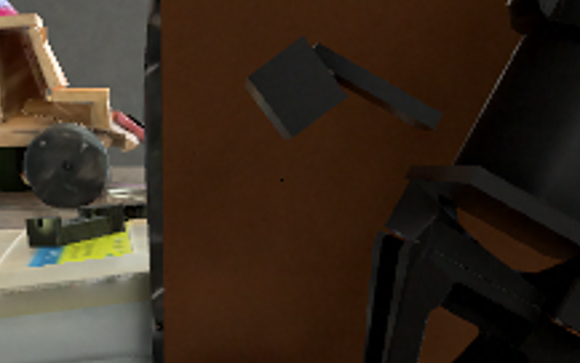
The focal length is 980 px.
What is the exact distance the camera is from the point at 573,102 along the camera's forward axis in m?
0.313

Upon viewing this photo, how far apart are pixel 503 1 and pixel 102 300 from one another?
0.728 feet

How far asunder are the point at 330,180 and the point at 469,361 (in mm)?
113

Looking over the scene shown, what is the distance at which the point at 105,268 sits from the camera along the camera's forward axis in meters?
0.450

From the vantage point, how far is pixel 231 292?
1.390 feet

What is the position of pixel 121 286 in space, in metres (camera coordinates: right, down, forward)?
(-0.076, 0.047, 0.434)

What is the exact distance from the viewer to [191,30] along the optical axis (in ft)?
1.348

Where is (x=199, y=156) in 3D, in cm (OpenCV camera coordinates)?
(-3.9, -1.1, 41.6)

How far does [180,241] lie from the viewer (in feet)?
1.369

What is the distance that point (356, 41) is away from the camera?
425 mm

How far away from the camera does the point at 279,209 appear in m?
0.425

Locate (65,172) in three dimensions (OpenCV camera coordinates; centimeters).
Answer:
(-25.9, -1.1, 112.3)

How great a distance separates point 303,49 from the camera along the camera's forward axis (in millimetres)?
313

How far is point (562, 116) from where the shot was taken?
31.3 centimetres
